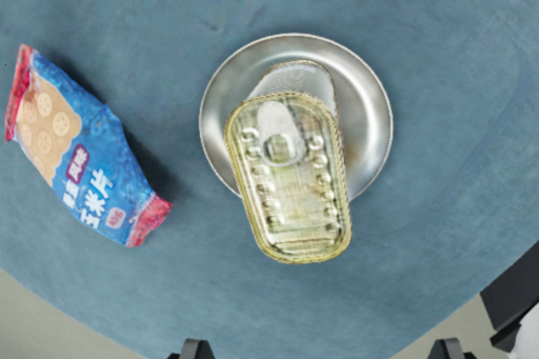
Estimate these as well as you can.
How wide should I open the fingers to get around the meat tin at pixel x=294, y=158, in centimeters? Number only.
5.5
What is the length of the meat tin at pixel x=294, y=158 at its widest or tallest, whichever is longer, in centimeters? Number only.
12.4
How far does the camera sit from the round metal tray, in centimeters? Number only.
25.2
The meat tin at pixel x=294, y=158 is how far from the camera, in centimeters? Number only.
16.3
